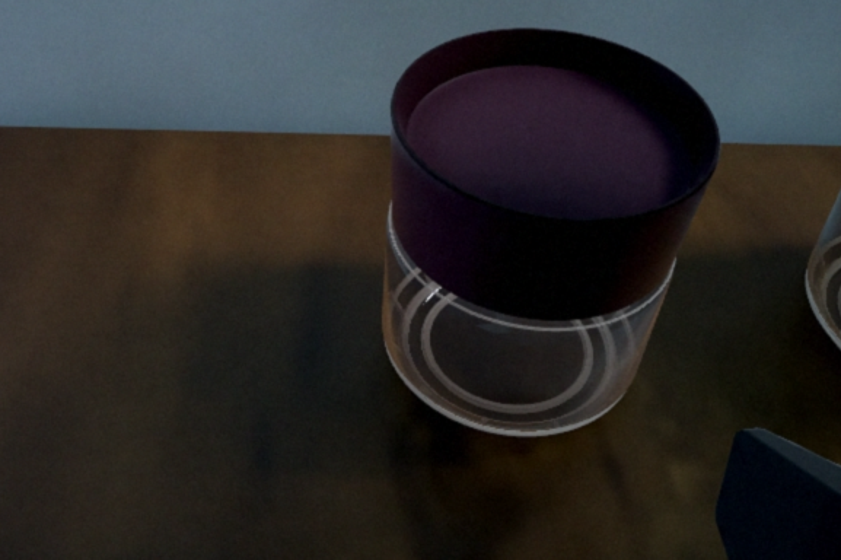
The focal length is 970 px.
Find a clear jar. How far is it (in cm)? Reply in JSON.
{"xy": [510, 387], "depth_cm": 29.3}
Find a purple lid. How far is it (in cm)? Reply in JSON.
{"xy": [572, 153], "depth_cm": 28.4}
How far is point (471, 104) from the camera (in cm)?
30.2
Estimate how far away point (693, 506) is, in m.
0.303
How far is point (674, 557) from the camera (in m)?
0.290
